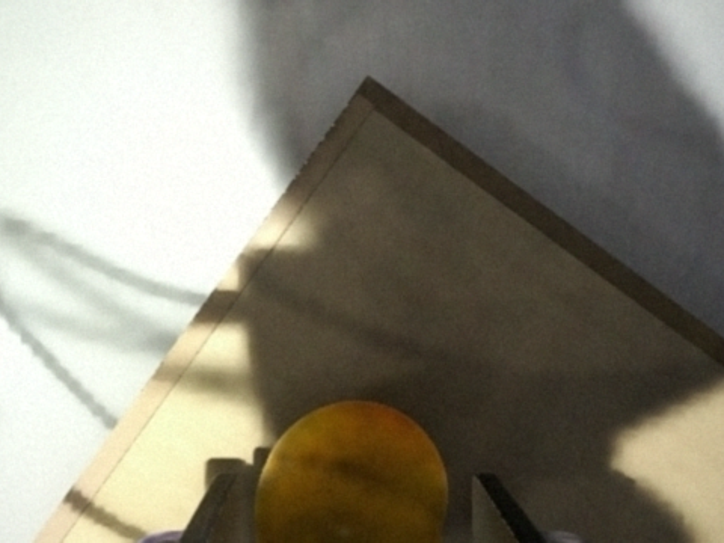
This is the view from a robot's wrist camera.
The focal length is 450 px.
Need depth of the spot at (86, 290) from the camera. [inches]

8.3 inches

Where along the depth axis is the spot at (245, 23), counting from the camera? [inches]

8.4 inches

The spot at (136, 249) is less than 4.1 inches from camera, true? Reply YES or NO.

NO

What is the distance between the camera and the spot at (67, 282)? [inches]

8.3 inches

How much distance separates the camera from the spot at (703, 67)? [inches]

9.0 inches

